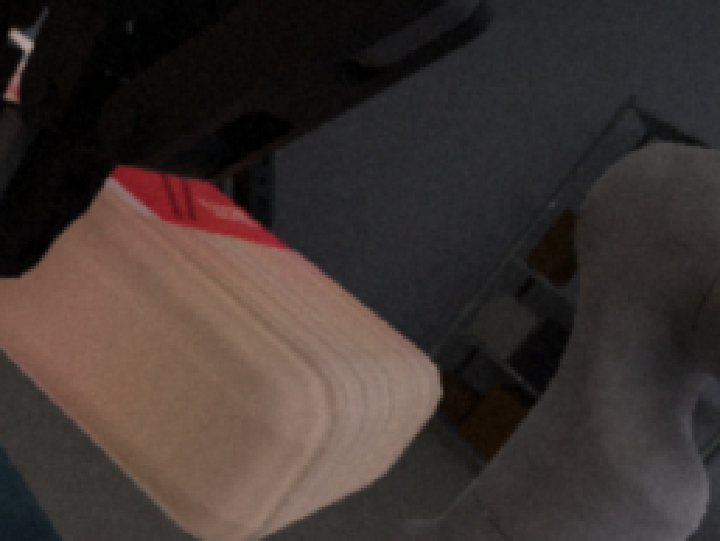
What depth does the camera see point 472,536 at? 18.1 in.
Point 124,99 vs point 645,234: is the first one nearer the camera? yes
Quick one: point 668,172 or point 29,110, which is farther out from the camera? That's point 668,172.
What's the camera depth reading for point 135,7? 4.9 in or so.
